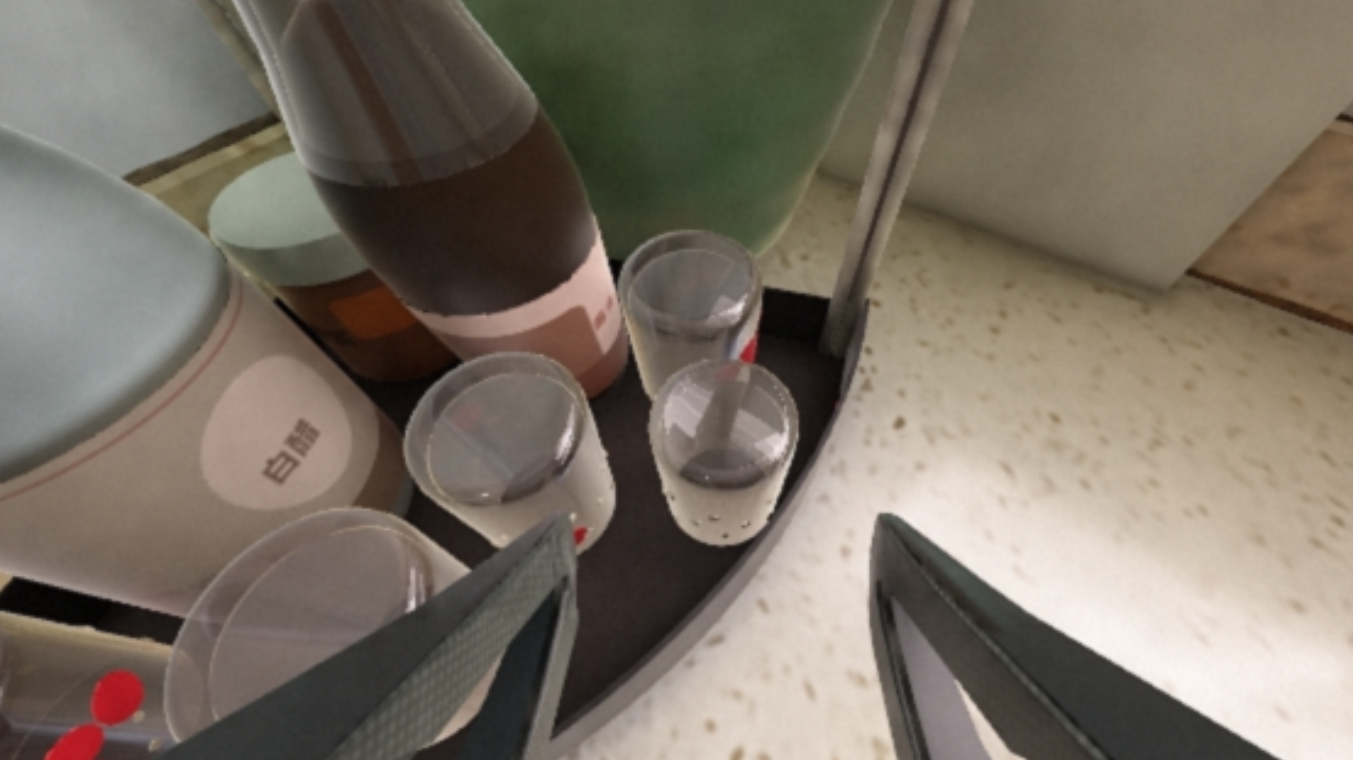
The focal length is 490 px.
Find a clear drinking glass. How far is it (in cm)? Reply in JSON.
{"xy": [496, 411], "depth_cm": 14.6}
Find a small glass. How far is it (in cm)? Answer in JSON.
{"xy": [716, 406], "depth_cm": 15.4}
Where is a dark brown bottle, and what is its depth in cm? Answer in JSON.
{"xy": [389, 57], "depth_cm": 8.7}
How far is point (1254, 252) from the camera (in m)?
0.269
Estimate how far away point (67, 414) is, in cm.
9.6
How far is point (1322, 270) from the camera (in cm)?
25.7
